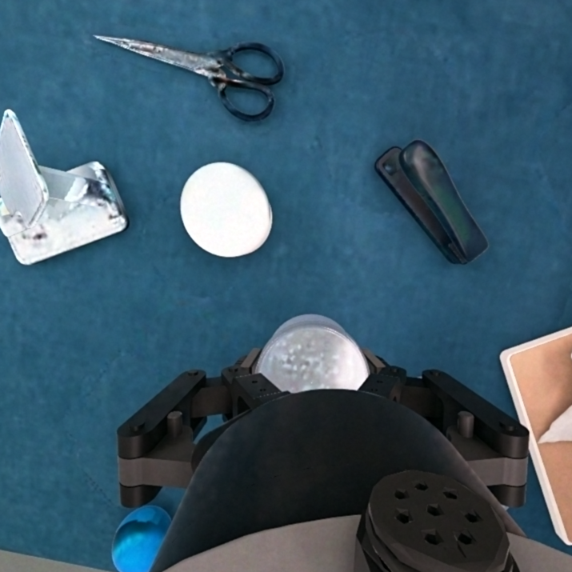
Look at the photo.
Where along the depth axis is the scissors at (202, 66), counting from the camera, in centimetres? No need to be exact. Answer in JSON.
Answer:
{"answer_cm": 28}
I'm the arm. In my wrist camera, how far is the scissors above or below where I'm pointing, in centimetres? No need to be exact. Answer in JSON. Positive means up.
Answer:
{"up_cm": 23}
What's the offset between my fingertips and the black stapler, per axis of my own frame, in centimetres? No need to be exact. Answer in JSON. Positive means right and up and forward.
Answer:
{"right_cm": 10, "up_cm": 11, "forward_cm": 6}
